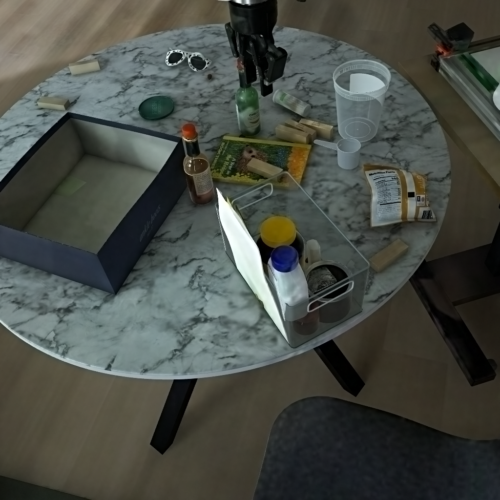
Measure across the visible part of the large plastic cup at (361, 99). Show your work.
Real size ≈ 10.0 cm
Edges: (335, 93), (383, 105)
Apparent size = sqrt((383 - 335)^2 + (105 - 93)^2) = 49 px
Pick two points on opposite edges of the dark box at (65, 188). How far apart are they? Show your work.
Real size ≈ 30.8 cm
Edges: (10, 170), (164, 221)
Apparent size = sqrt((164 - 10)^2 + (221 - 170)^2) = 162 px
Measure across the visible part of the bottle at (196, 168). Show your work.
Real size ≈ 4.8 cm
Edges: (184, 171), (209, 166)
Apparent size = sqrt((209 - 184)^2 + (171 - 166)^2) = 25 px
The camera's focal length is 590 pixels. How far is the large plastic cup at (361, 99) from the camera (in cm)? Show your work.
Depth = focal length * real size / apparent size = 590 * 10.0 / 49 = 120.4 cm
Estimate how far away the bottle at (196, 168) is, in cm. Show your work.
Depth = focal length * real size / apparent size = 590 * 4.8 / 25 = 113.3 cm
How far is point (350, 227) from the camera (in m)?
1.099
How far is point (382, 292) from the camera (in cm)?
100.3
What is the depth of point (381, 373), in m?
1.714
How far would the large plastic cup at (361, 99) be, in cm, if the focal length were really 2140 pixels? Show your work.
Depth = focal length * real size / apparent size = 2140 * 10.0 / 49 = 436.7 cm
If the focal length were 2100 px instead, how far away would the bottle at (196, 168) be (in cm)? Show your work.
Depth = focal length * real size / apparent size = 2100 * 4.8 / 25 = 403.2 cm
